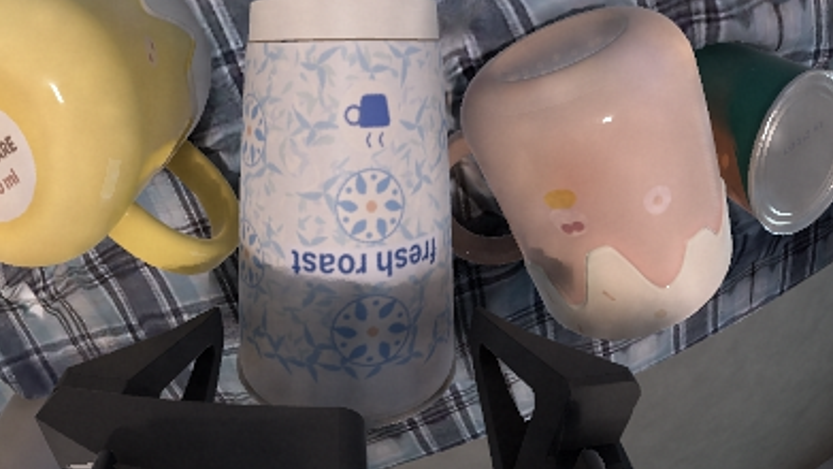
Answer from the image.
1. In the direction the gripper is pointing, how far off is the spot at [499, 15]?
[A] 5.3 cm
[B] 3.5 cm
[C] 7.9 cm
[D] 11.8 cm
A
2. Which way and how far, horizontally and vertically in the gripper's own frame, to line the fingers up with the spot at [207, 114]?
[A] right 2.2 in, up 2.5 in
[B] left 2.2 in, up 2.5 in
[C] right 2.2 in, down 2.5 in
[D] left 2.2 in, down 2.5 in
B
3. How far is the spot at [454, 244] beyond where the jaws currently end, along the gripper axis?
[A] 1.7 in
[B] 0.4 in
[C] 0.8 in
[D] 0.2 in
A
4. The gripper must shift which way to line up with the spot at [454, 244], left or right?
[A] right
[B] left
A
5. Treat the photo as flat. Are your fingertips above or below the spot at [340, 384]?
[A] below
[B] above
B
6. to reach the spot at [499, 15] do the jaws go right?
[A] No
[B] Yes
B
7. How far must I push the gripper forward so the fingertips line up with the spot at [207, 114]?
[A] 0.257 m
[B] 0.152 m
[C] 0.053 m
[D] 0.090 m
C
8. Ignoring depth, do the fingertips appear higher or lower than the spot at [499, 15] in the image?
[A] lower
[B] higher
A
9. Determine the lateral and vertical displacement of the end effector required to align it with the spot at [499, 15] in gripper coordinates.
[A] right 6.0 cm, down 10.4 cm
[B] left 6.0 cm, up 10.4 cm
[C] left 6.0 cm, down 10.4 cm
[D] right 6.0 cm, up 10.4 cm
D
